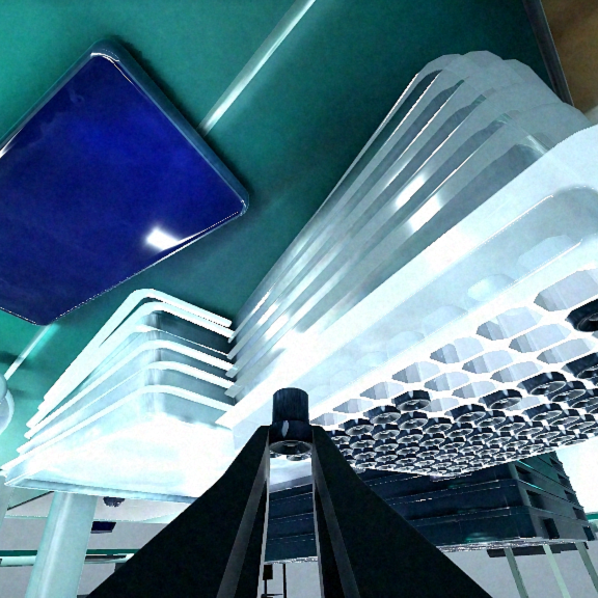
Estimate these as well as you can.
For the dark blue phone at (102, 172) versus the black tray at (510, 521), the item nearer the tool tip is the dark blue phone.
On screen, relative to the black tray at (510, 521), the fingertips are higher.
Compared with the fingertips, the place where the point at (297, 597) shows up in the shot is lower.
